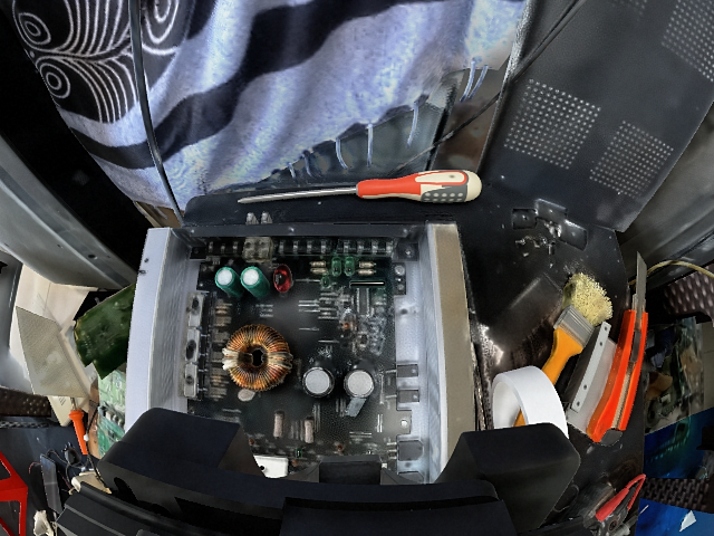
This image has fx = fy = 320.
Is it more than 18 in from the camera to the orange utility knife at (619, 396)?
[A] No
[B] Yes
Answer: [A] No
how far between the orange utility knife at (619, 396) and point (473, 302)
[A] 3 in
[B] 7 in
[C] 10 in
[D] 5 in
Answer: [B] 7 in
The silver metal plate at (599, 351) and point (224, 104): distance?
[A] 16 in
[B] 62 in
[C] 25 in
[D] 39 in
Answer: [A] 16 in
